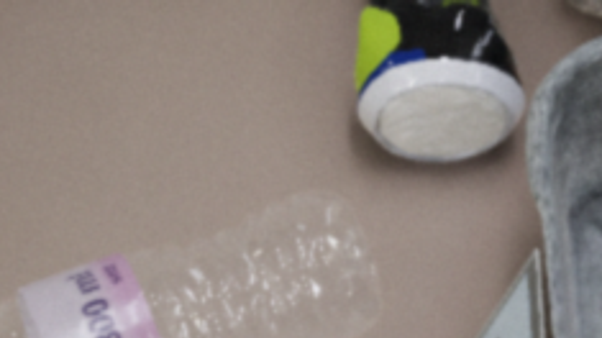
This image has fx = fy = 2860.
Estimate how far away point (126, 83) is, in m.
1.009
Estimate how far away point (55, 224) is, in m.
0.980
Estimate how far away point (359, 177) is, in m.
0.986
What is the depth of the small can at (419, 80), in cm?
94.7
